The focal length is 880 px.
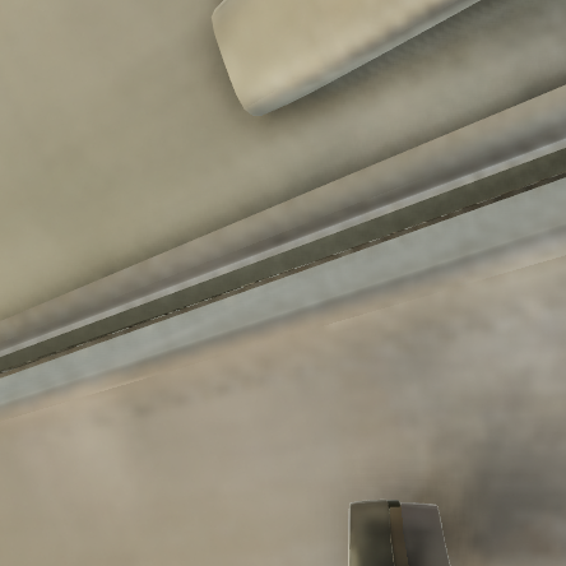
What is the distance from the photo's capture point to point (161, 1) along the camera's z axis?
194 millimetres

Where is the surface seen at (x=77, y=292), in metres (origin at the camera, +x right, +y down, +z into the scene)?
(-0.054, 0.002, 0.232)

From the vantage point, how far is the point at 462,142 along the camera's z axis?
156 mm

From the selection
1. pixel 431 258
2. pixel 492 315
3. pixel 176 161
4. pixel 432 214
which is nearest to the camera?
pixel 492 315

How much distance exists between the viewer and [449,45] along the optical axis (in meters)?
0.158

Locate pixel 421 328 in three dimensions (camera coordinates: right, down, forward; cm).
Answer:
(2.0, 0.7, 12.7)

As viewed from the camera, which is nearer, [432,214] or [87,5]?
[87,5]

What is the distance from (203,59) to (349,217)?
0.159 ft

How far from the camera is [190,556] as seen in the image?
0.552 feet

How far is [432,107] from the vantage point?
16.4 cm

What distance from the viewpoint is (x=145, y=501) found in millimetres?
173

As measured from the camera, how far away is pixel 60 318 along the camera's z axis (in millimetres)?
242

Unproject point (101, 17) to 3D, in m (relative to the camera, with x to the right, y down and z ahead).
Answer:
(-0.042, -0.062, 0.206)

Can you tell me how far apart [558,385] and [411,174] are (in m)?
0.061

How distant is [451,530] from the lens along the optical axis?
0.428 ft

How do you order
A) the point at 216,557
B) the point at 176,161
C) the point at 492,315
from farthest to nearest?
the point at 176,161
the point at 216,557
the point at 492,315

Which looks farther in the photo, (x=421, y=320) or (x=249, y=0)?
(x=249, y=0)

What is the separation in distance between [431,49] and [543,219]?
0.147 feet

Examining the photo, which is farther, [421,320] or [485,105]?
[485,105]

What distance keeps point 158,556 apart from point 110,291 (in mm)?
75

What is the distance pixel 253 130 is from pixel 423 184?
4.3 cm

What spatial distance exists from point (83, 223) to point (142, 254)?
0.021 metres

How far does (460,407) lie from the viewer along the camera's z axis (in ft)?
0.411
